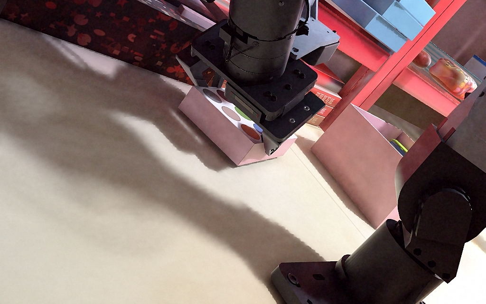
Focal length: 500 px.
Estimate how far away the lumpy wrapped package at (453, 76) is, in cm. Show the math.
Actual size ≈ 4.9 cm
Edge pixels: (444, 88), (460, 68)
Size in the image = √((460 − 444)² + (88 − 68)²) = 26 px
Depth = focal length × actual size / size in the image = 500 × 4.9 / 26 = 94.2 cm
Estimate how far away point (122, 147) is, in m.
0.38
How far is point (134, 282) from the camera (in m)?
0.27
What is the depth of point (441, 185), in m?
0.34
